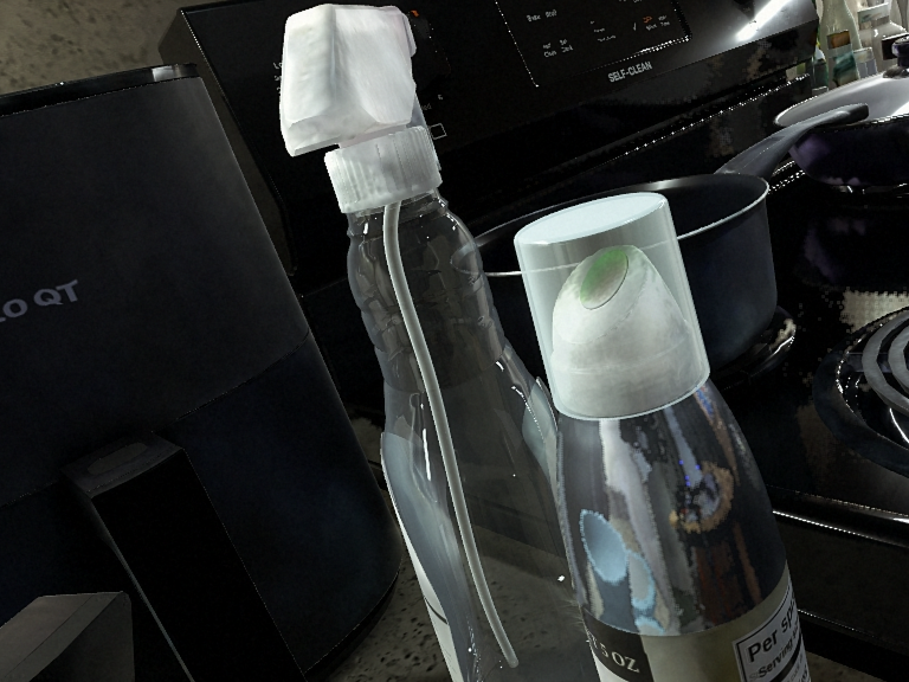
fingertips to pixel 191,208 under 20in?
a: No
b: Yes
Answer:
b: Yes
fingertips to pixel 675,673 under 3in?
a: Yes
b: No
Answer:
b: No
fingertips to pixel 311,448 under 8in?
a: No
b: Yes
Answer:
a: No
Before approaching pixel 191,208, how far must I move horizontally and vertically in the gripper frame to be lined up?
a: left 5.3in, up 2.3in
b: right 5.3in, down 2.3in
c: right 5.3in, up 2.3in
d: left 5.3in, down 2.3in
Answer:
a: left 5.3in, up 2.3in
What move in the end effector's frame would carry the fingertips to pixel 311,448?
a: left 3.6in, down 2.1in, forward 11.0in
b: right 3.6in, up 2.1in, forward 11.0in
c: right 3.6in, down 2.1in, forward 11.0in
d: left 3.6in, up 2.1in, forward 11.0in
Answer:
a: left 3.6in, down 2.1in, forward 11.0in
